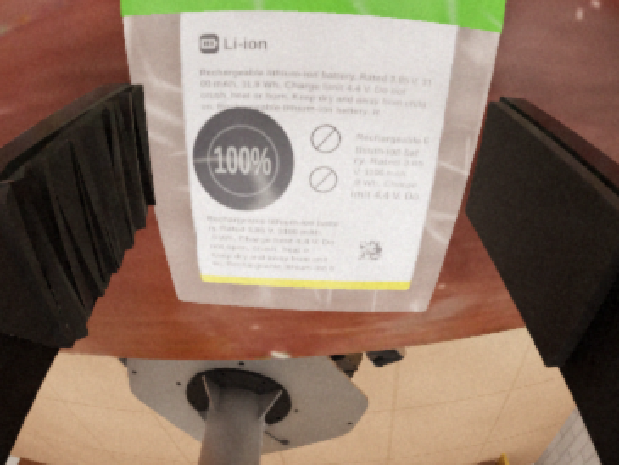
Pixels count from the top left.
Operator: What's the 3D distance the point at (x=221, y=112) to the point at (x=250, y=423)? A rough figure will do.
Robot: ~33 inches
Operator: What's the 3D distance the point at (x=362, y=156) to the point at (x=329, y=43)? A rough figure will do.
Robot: ~1 inch
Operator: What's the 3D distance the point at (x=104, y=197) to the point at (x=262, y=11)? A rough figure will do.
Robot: ~2 inches
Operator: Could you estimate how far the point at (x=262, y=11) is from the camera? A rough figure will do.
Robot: ~3 inches
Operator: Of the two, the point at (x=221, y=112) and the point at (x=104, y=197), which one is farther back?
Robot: the point at (x=221, y=112)
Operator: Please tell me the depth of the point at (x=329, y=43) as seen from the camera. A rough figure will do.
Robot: ~3 inches
